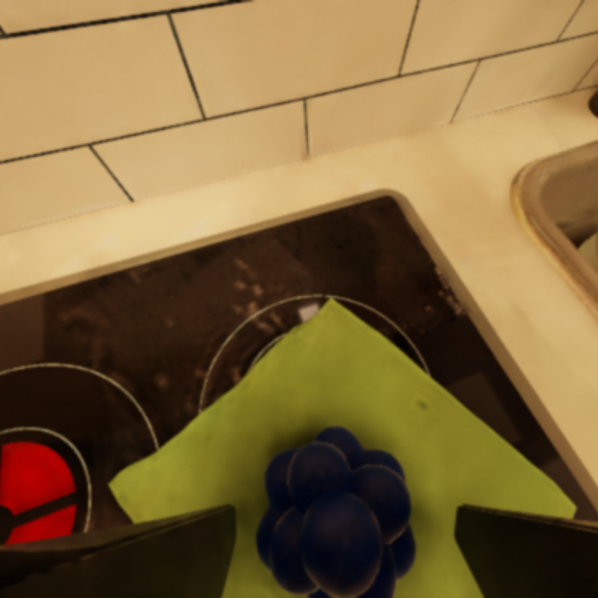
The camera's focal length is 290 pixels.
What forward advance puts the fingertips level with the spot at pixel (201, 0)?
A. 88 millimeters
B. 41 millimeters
B
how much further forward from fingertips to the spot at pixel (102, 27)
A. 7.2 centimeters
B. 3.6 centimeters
B
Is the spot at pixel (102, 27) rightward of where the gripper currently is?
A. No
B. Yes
A
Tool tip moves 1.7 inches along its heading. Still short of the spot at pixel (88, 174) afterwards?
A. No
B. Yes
B
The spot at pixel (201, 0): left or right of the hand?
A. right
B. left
B
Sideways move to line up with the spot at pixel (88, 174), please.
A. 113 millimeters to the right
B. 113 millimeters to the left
B
